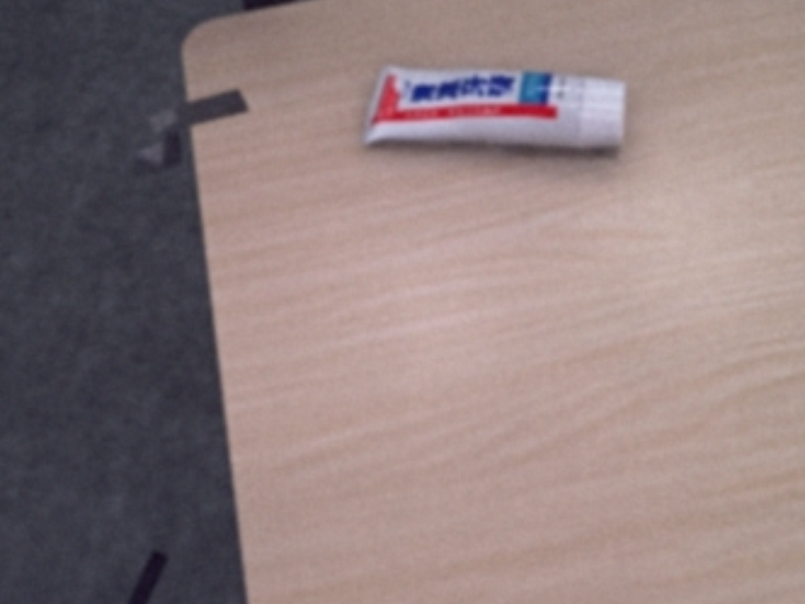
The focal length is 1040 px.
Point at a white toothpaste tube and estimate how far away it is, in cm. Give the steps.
Position in the image: (500, 115)
Opposite edges: (371, 105), (625, 108)
Apparent size = sqrt((625 - 371)**2 + (108 - 105)**2) = 254 px
True size ~ 15.2 cm
Depth = focal length * true size / apparent size = 1040 * 15.2 / 254 = 62.2 cm
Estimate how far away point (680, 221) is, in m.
0.581
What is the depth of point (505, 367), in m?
0.539
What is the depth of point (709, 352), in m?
0.530
